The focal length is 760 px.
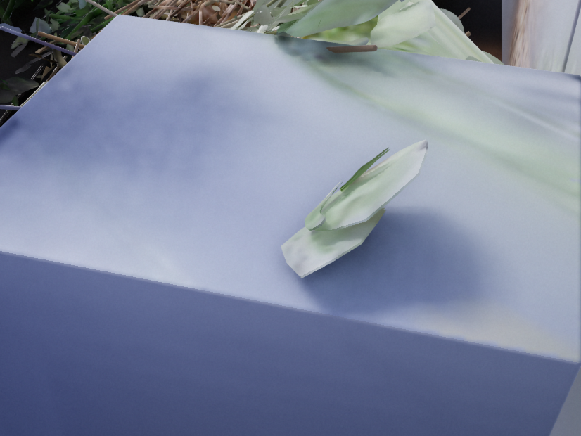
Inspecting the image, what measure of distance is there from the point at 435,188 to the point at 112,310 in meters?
0.133

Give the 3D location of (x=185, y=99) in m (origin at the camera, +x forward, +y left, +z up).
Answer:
(0.346, 0.048, 0.054)

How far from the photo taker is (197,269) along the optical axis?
0.857 feet

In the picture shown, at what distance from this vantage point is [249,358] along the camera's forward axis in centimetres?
27.1

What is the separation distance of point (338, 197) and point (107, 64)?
0.157 metres

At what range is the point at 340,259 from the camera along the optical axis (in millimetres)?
268

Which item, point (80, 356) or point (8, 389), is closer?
point (80, 356)

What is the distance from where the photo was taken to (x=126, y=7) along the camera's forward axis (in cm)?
72.0

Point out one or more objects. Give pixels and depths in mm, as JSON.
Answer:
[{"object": "cabbage leaf", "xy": [347, 230], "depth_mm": 255}]

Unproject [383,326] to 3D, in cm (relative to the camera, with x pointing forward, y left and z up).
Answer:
(24.5, -3.0, -3.5)

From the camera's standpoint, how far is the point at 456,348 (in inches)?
9.59

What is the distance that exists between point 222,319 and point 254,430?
0.063m

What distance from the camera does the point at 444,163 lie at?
314 mm

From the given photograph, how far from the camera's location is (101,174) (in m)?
0.301

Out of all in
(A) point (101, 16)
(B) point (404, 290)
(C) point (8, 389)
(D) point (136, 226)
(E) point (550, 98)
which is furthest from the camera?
(A) point (101, 16)

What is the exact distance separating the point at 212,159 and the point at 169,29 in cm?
11.9

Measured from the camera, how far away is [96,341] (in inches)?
11.27

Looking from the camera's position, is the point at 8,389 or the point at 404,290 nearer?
the point at 404,290
